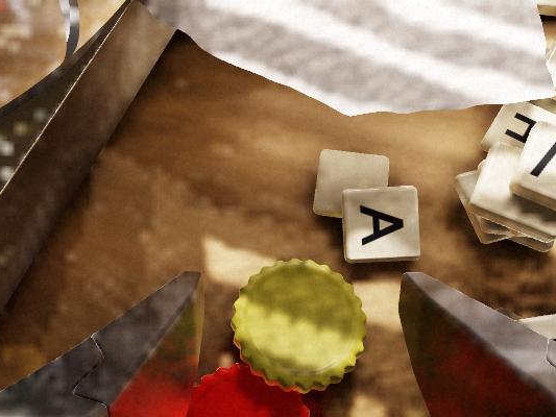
range to the spot at (533, 143): 11.1 centimeters
the spot at (300, 244) observed depth: 13.0 centimeters
camera range to the yellow disc near (286, 322): 11.4 centimeters
foreground pick, the spot at (102, 379) vs the spot at (529, 272): the spot at (102, 379)
depth at the letter tile near (389, 219): 12.4 centimeters
Euclidean distance the yellow disc near (286, 322) to the letter tile near (389, 219): 3.7 centimeters
